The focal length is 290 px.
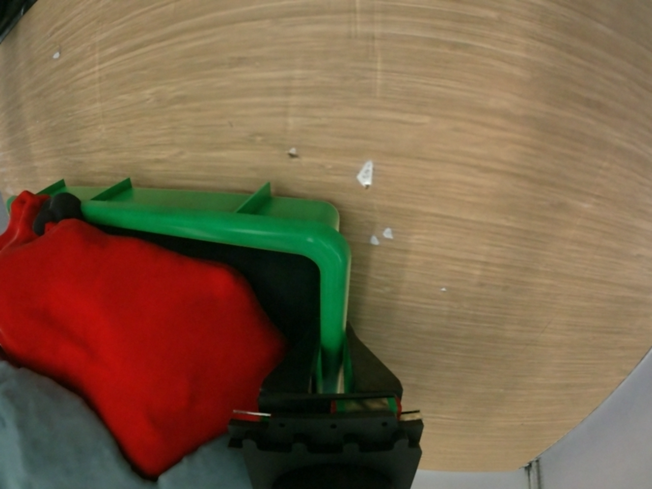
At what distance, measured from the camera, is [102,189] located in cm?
20.7

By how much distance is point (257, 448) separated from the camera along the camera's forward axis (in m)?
0.095

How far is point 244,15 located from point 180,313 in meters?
0.172

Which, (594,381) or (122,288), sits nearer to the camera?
(122,288)

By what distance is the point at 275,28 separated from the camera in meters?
0.138

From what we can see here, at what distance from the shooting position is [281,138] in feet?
0.568

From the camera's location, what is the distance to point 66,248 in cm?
11.2

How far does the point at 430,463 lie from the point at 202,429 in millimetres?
428

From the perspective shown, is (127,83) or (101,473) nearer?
(101,473)

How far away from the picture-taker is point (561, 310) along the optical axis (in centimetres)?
17.9

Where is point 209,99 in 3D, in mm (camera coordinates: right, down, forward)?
(-78, -97, 170)

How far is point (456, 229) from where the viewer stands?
174 mm

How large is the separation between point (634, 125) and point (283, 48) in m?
0.227

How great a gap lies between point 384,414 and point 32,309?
0.179 metres

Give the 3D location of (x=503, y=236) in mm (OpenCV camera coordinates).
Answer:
(115, -5, 166)

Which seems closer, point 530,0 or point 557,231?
point 530,0

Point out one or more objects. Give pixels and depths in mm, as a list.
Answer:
- green bin (157, 207): 140 mm

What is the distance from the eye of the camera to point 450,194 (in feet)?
0.538
